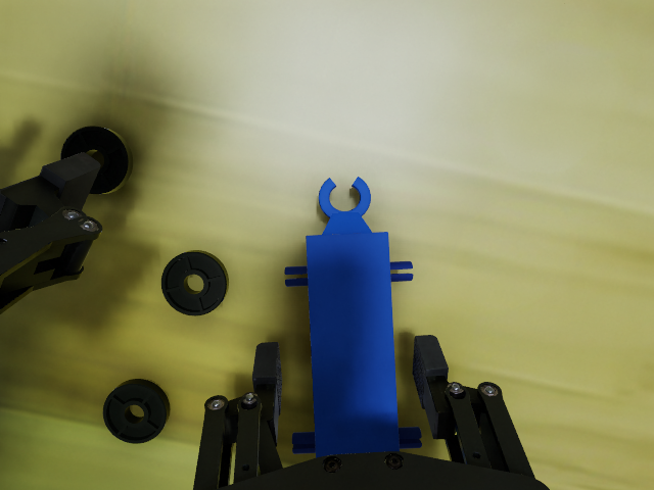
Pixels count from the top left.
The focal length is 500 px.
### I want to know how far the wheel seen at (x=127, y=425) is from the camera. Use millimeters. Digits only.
213

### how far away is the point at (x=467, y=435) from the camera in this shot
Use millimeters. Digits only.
141

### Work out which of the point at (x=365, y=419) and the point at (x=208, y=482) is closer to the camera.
point at (x=208, y=482)

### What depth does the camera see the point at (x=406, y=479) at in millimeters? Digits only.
125

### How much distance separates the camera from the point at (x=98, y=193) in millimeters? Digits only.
202

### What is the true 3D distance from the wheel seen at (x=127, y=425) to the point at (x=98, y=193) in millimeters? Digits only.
98

